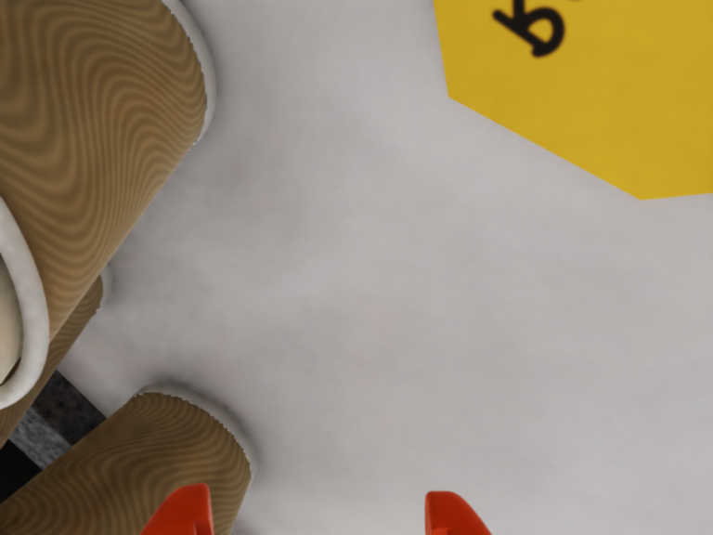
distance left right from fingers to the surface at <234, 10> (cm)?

2.3 left

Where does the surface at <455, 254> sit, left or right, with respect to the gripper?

right

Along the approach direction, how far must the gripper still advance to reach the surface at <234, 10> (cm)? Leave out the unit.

11.3

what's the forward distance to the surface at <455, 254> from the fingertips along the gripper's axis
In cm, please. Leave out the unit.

9.2

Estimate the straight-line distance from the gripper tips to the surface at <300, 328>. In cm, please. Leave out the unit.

12.5

